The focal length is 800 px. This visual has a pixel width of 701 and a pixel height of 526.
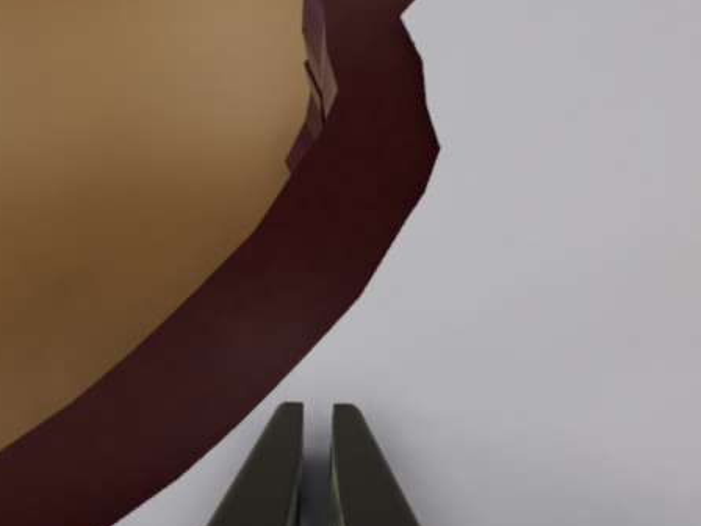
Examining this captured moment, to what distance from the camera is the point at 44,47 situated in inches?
9.57

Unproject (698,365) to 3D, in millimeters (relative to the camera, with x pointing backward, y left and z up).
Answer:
(-118, -50, -15)

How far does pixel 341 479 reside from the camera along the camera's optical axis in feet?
0.273

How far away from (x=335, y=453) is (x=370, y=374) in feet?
0.087

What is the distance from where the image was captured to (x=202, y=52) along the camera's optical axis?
0.245 meters

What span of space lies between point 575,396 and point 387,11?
6.8cm

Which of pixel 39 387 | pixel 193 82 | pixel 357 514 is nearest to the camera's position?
pixel 357 514

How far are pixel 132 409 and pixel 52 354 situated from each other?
115 mm

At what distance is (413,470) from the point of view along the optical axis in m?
0.112

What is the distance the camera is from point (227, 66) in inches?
9.61

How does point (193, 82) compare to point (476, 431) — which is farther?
point (193, 82)

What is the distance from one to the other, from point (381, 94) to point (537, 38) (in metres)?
0.027

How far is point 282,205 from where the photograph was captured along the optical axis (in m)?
0.123

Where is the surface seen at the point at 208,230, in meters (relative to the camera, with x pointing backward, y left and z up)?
(-0.229, 0.041, 0.009)

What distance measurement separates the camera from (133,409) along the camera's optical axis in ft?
0.375

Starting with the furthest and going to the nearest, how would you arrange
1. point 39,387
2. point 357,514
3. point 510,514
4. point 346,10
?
point 39,387 > point 346,10 > point 510,514 > point 357,514

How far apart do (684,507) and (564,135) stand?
0.057m

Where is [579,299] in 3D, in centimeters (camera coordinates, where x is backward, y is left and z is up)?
(-12.0, -3.4, -0.5)

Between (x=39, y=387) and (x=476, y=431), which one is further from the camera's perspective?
(x=39, y=387)

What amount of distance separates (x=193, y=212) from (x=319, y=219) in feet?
0.380

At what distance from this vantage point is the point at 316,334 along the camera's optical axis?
11.8cm

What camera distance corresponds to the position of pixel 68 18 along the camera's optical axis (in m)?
0.246

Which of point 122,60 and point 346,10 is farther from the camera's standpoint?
point 122,60
